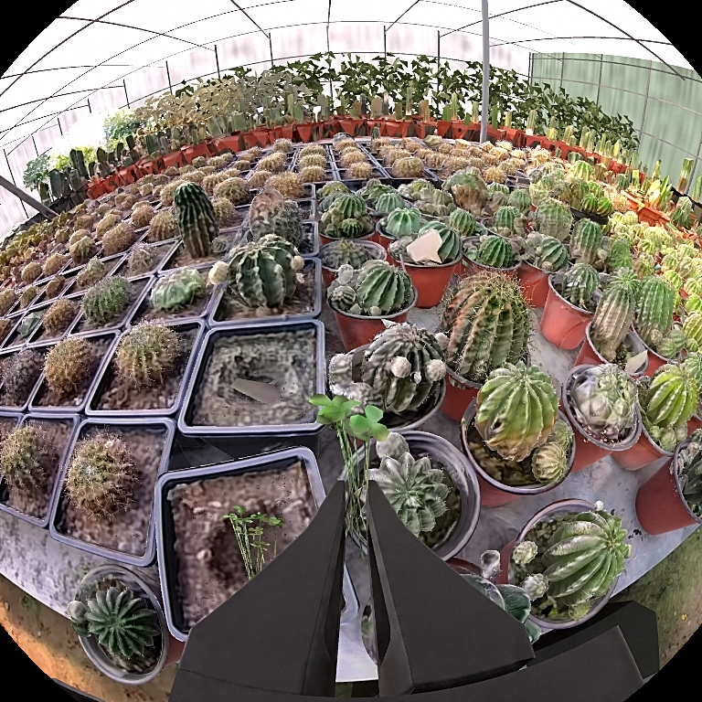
Operator: Estimate how far from the lens the clover weed @ (380, 431) is. Report lengths in inches.
Robot: 3.5
Operator: What's the camera's distance to the potted cactus @ (515, 411)? Report lengths in inches.
Robot: 8.2
Operator: Depth to the surface at (55, 330), please. Report lengths in inches.
Robot: 14.5
Operator: Of the surface at (143, 302) and the surface at (418, 167), which has the smaller depth?
Robot: surface at (143, 302)
Operator: Tell me the distance from the viewpoint to the surface at (382, 486). Report lengths in inches.
Robot: 7.4
